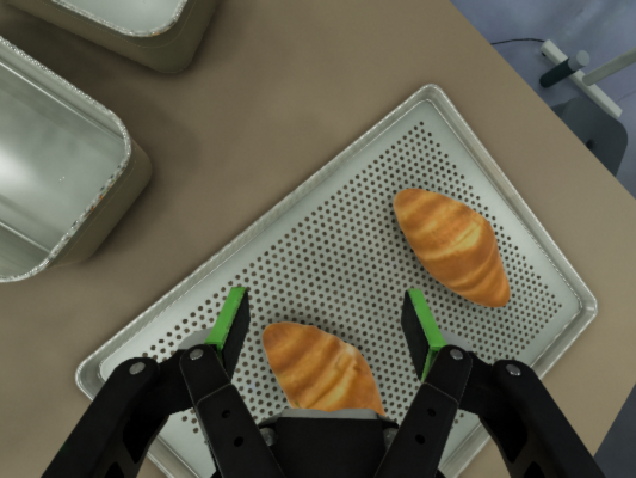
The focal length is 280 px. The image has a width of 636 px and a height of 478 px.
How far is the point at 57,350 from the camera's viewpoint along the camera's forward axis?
0.770ft

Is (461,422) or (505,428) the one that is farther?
(461,422)

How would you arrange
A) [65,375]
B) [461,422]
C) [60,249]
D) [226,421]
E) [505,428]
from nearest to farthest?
[226,421], [505,428], [60,249], [65,375], [461,422]

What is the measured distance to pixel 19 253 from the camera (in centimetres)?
21.3

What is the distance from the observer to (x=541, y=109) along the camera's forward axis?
0.308m

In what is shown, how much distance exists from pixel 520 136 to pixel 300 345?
0.320 m

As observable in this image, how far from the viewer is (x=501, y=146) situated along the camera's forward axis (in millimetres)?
299

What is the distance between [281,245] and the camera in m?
0.260

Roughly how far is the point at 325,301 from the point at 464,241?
0.440 feet

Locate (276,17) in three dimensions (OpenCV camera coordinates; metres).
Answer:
(-0.039, -0.210, 0.269)

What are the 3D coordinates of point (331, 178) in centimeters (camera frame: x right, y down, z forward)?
(1.4, -5.7, 26.8)

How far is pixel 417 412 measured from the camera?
0.081m

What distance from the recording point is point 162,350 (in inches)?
9.65

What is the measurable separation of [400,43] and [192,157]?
0.775ft

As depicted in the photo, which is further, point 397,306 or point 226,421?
point 397,306

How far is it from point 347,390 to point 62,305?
0.240 meters

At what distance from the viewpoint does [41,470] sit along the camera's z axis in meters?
0.230

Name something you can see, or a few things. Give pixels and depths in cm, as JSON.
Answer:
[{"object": "silver perforated tray", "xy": [184, 302], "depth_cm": 24.7}, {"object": "brown bread", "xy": [452, 232], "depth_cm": 23.7}, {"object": "dark cylinder", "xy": [547, 83], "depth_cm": 131.0}]
